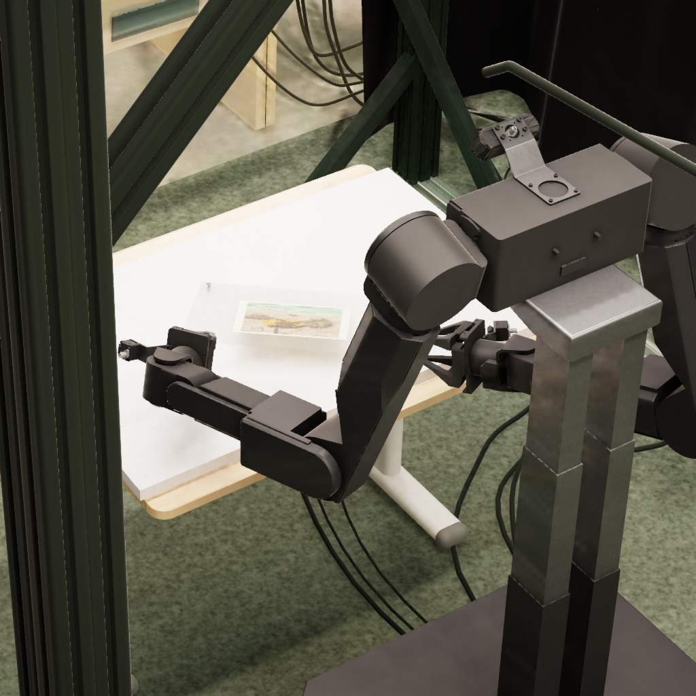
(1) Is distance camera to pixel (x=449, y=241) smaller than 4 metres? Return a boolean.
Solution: true
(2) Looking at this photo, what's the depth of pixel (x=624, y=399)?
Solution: It's 3.16 metres away.
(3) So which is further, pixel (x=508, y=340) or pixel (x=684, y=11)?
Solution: Looks like pixel (x=684, y=11).
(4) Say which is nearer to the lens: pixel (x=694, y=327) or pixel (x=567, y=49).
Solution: Pixel (x=694, y=327) sits closer.
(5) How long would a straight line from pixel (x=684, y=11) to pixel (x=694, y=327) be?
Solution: 1.44 metres
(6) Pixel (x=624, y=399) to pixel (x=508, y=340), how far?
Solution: Approximately 0.41 metres.
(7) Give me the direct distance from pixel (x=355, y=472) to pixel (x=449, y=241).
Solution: I'd say 0.39 metres.
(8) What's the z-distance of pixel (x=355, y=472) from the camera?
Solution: Somewhere near 3.19 metres.
